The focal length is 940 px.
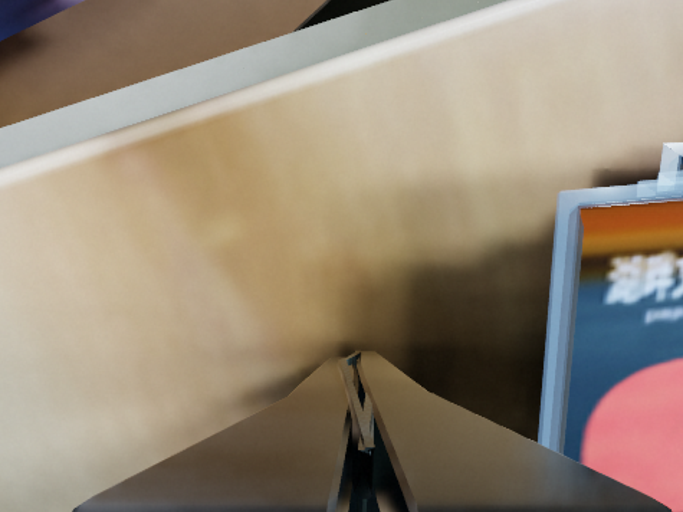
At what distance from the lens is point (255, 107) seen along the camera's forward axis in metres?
0.129

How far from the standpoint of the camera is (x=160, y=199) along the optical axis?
0.433 feet

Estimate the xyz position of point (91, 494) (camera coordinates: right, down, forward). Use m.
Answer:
(-0.040, 0.038, 0.149)

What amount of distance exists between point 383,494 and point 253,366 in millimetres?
54

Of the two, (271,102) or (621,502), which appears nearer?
(621,502)

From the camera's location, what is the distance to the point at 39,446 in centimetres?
14.4

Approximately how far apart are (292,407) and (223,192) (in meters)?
0.039

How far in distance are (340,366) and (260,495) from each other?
0.187 ft

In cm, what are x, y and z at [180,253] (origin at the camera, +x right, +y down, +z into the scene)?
(-2.3, 0.0, 13.6)

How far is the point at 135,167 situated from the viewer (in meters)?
0.130

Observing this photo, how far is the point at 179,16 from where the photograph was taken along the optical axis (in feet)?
1.151

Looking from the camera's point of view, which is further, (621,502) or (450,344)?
(450,344)

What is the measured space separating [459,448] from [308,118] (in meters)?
0.059

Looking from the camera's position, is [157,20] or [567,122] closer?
[567,122]

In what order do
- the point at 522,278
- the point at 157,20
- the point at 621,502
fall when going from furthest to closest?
1. the point at 157,20
2. the point at 522,278
3. the point at 621,502

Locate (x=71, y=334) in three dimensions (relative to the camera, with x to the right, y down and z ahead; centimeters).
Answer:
(-4.0, 1.1, 13.7)

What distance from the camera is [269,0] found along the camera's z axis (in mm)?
346

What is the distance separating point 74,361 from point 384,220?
0.166 ft

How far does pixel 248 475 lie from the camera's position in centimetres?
8.1

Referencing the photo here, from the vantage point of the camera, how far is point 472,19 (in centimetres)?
13.1

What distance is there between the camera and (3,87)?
0.361 metres

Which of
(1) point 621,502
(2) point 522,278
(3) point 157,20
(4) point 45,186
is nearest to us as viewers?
(1) point 621,502

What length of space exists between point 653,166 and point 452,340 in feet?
0.135
